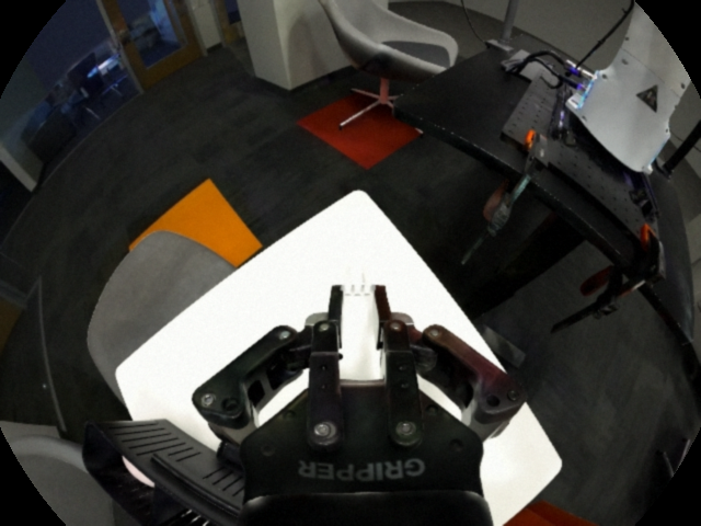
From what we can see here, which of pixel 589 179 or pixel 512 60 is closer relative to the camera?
pixel 589 179

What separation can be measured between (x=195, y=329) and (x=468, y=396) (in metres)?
0.290

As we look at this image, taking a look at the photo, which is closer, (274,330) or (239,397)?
(239,397)

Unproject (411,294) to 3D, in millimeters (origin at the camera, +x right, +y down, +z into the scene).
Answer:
(66, 34, 285)

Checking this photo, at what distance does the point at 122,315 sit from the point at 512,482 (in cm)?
87.0

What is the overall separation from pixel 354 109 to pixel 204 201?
3.450 feet

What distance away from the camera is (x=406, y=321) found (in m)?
0.135

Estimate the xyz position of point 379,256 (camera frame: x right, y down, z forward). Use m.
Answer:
(0.033, -0.007, 0.305)

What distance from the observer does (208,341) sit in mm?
265

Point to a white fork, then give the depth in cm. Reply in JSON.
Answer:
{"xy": [356, 282], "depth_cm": 20.2}

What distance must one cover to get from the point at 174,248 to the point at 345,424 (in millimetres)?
737

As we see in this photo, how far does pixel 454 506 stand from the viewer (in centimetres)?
3.7

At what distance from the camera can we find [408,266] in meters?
0.299

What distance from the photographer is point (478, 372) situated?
94mm

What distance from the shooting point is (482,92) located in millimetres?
342

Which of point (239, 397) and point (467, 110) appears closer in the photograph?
point (239, 397)

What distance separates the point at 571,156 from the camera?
25.9cm

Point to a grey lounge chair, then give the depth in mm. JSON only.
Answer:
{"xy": [412, 48], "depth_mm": 1148}

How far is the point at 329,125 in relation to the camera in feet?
4.650
